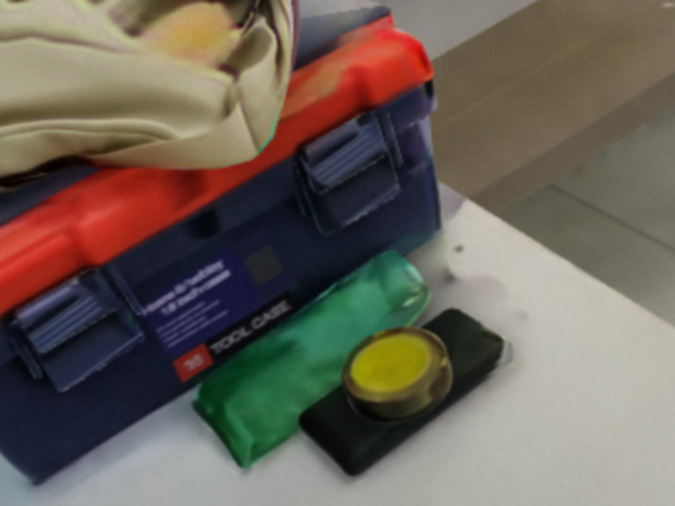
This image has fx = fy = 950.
(1) How far is the yellow tape roll at (392, 379) from where the picture was taken in centimeters? Digits only.
Solution: 60.6
(2) What's the range from the camera to the spot at pixel (79, 316) in centimeters? Digits only.
Solution: 60.3
(3) Find the distance between the spot at pixel (392, 56) and the camera. Use centimeters. Digits only.
Solution: 65.3
(4) Which has the larger distance to the camera, the green pouch at (309, 351) or the spot at pixel (32, 50)?
Solution: green pouch at (309, 351)
(5) Report the depth value at the spot at pixel (6, 426). Use centimeters. Digits only.
Solution: 62.1
